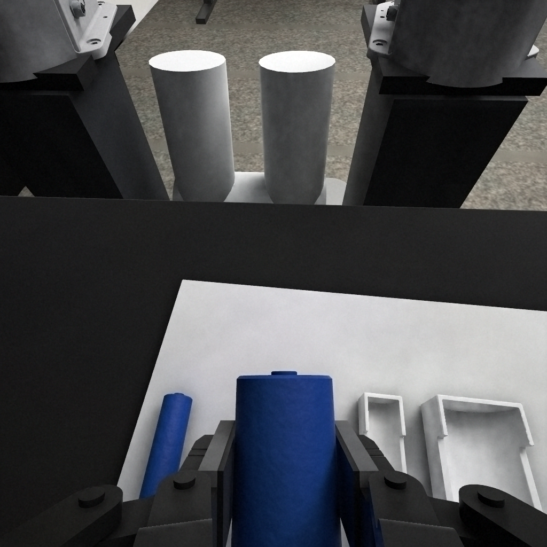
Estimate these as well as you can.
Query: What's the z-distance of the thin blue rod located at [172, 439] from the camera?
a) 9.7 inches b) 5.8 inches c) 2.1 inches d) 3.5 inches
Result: b
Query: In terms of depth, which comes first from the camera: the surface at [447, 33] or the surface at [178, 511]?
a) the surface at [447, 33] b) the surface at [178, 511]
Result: b
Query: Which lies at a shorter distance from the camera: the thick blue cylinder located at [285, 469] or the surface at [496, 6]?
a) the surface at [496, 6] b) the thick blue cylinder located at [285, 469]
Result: b
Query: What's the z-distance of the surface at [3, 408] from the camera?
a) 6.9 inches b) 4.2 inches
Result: a
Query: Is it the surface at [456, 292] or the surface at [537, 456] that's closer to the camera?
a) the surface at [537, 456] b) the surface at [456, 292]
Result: a
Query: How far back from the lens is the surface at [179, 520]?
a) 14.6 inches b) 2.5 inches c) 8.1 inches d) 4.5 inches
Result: b
